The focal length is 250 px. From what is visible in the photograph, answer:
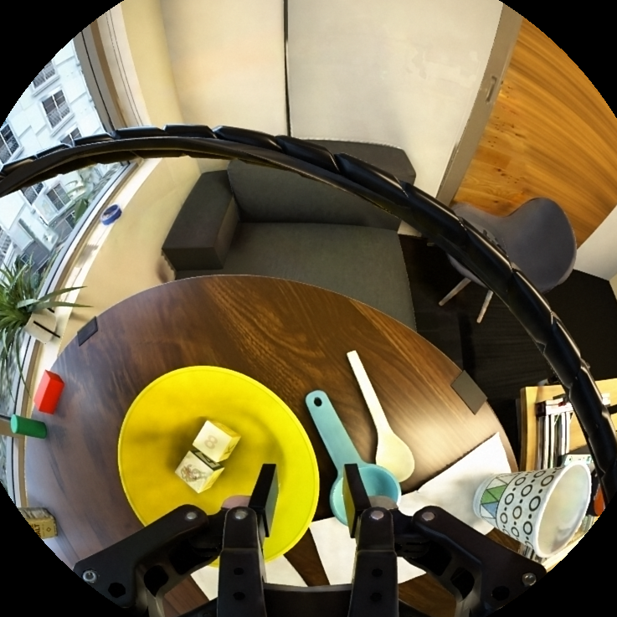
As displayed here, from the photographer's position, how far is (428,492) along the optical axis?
6.98 inches

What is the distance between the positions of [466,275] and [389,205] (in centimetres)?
124.2

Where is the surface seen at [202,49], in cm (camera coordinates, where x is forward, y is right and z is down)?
(60.8, -50.4, -120.2)

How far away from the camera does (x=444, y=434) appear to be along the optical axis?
212 millimetres

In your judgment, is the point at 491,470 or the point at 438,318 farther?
the point at 438,318

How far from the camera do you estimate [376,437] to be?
0.217 meters

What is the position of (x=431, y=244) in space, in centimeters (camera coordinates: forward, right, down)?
(163.0, 91.2, -47.0)

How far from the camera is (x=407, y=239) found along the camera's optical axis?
67.18 inches

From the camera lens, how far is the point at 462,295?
1.493 metres

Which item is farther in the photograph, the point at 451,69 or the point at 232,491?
the point at 451,69

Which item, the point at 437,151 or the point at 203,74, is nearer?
the point at 203,74

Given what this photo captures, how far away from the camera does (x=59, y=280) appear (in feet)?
1.770

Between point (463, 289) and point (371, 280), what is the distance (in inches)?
36.11

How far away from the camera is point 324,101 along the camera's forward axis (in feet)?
2.976

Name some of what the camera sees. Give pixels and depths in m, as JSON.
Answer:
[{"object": "patterned paper cup", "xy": [501, 503], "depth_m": 0.125}, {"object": "red block", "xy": [53, 387], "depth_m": 0.207}, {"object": "toy block", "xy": [200, 468], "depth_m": 0.173}, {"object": "potted green plant", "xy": [45, 327], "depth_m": 0.411}, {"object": "cream spoon", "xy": [391, 449], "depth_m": 0.207}]

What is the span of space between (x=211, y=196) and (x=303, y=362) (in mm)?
1189

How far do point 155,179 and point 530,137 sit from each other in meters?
2.085

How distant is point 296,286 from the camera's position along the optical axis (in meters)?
0.298
